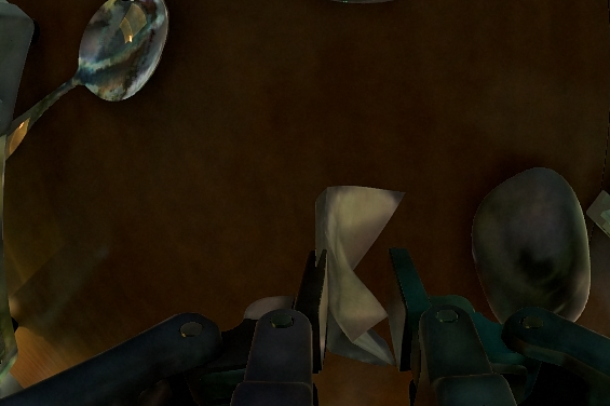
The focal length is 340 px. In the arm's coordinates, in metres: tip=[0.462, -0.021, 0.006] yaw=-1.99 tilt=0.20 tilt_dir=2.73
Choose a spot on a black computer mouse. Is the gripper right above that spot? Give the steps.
Black computer mouse: at (545, 251)
Going straight down, the gripper lands at: (354, 217)
Error right in the picture: about 0.077 m
Error up in the picture: about 0.001 m
Picture right, in the arm's axes = (cos(yaw), sin(yaw)) = (cos(-1.99), sin(-1.99)) = (-0.407, -0.913)
Picture up, in the arm's axes = (-sin(yaw), cos(yaw)) = (0.913, -0.407)
Move = error right * picture right + error up * picture up = 0.077 * (-0.407, -0.913) + 0.001 * (0.913, -0.407) = (-0.030, -0.071) m
Target = tip + move = (0.462, -0.021) + (-0.030, -0.071) = (0.432, -0.092) m
Distance to move = sqrt((-0.030)^2 + (-0.071)^2) = 0.077 m
Lined up (within 0.02 m)? 0.077 >= 0.02, so no
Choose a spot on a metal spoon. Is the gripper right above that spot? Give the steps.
Metal spoon: at (124, 29)
Going straight down, the gripper lands at: (354, 217)
Error right in the picture: about -0.096 m
Error up in the picture: about 0.087 m
Picture right, in the arm's axes = (cos(yaw), sin(yaw)) = (cos(-1.99), sin(-1.99)) = (-0.407, -0.913)
Picture up, in the arm's axes = (-sin(yaw), cos(yaw)) = (0.913, -0.407)
Move = error right * picture right + error up * picture up = -0.096 * (-0.407, -0.913) + 0.087 * (0.913, -0.407) = (0.119, 0.052) m
Target = tip + move = (0.462, -0.021) + (0.119, 0.052) = (0.581, 0.031) m
Distance to move = sqrt(0.119^2 + 0.052^2) = 0.130 m
Lined up (within 0.02 m)? 0.130 >= 0.02, so no
